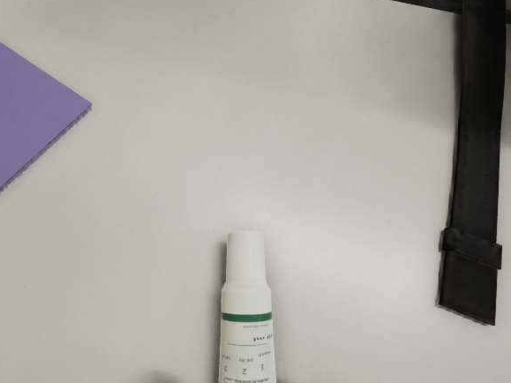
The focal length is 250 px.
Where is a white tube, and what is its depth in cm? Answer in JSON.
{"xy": [246, 340], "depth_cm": 9.8}
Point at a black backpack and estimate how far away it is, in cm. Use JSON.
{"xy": [483, 148], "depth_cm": 14.9}
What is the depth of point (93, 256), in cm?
13.2
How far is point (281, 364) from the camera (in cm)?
11.5
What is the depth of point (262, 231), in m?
0.136
